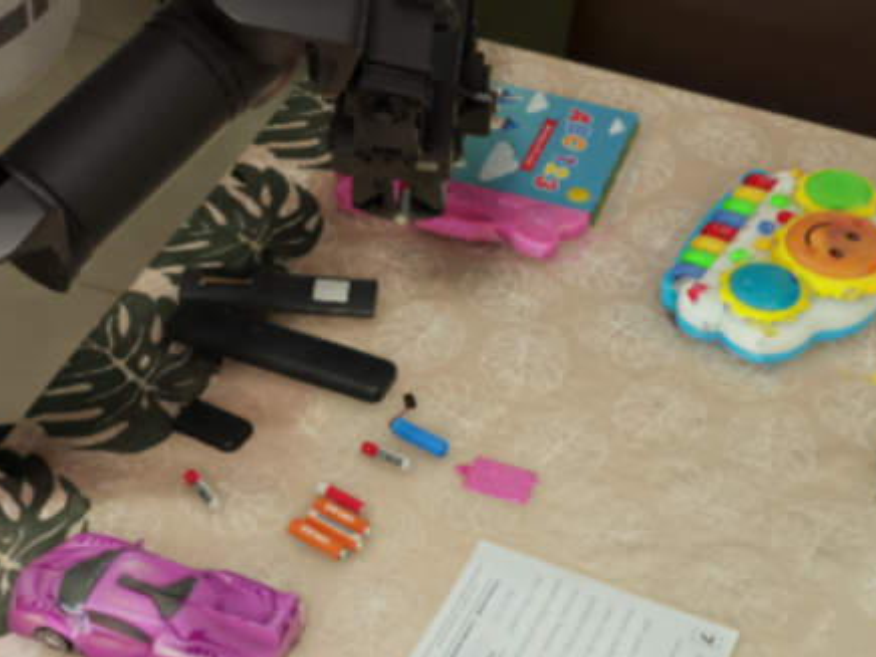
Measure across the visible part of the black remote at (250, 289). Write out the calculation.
True size ≈ 17.4 cm
Edge pixels: (178, 283), (375, 301)
Size in the image = √((375 - 178)² + (301 - 283)²) = 198 px
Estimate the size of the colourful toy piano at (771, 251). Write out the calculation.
True size ≈ 18.1 cm
Edge pixels: (711, 210), (871, 320)
Size in the image = √((871 - 711)² + (320 - 210)²) = 194 px
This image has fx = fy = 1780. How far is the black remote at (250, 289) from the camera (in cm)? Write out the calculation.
Distance from the camera = focal length · true size / size in the image = 1780 · 17.4 / 198 = 156.4 cm
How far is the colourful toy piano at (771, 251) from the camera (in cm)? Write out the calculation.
Distance from the camera = focal length · true size / size in the image = 1780 · 18.1 / 194 = 166.1 cm
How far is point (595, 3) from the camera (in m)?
2.029
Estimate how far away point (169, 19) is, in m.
1.013
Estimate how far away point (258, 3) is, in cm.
98.3
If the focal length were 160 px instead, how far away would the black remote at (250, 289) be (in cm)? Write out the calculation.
Distance from the camera = focal length · true size / size in the image = 160 · 17.4 / 198 = 14.1 cm
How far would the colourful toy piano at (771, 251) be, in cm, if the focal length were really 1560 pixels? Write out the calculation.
Distance from the camera = focal length · true size / size in the image = 1560 · 18.1 / 194 = 145.5 cm
